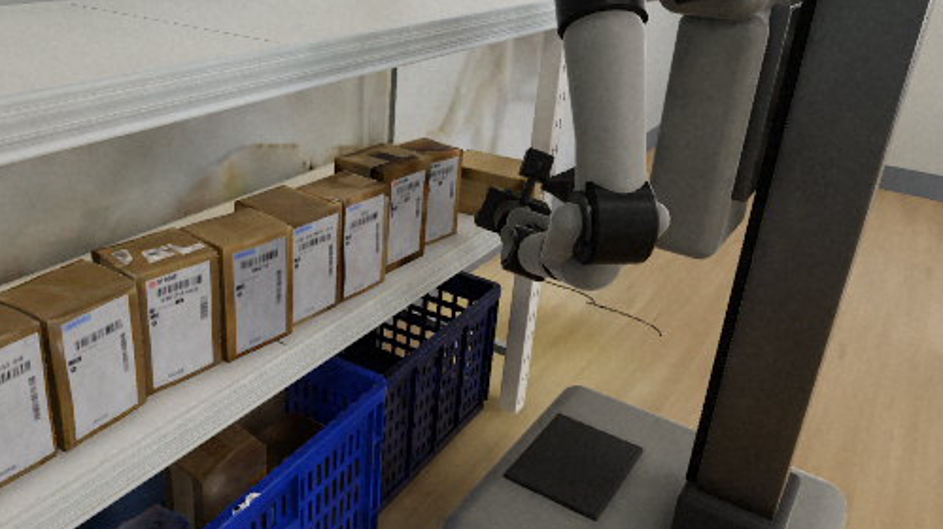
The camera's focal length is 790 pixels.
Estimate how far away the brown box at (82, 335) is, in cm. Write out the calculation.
Physical span ≈ 16.4 cm
Endpoints: (53, 270), (120, 419)
Span in the image = √((120 − 53)² + (419 − 270)²) = 163 px
Distance = focal length × physical span / span in the image = 790 × 16.4 / 163 = 79.5 cm
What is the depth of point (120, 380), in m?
0.79
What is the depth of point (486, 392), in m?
1.68
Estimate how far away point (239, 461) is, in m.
1.00
